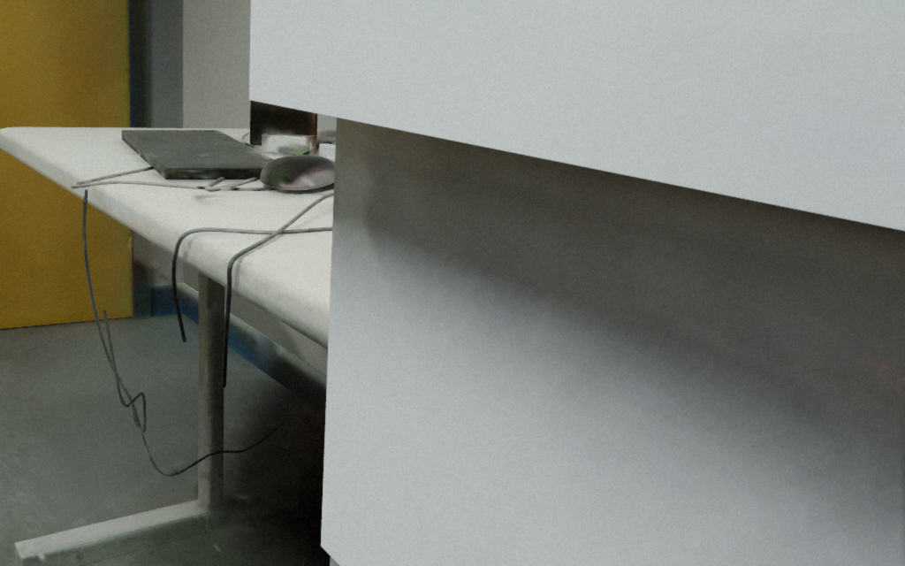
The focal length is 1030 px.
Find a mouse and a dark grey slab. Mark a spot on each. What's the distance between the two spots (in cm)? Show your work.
Mouse: pixel (321, 171), depth ≈ 114.3 cm
Dark grey slab: pixel (194, 161), depth ≈ 123.5 cm
Difference across the image ≈ 16.5 cm
Depth difference = 123.5 - 114.3 = 9.2 cm
Distance = √(difference across the image² + depth difference²) = √(16.5² + 9.2²) = 18.9 cm
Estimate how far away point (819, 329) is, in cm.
14.4
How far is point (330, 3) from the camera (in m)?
0.226
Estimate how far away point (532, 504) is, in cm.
20.6
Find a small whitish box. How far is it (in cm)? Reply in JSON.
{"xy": [284, 144], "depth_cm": 148.2}
